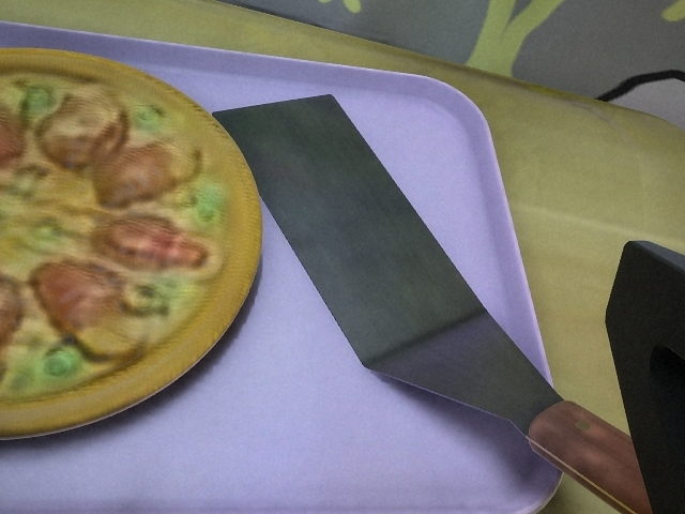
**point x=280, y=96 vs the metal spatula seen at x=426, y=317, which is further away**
point x=280, y=96

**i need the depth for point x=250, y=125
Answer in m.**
0.326 m

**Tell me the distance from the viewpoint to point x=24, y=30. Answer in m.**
0.319 m

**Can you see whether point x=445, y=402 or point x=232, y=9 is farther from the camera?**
point x=232, y=9

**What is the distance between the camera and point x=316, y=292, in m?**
0.284 m

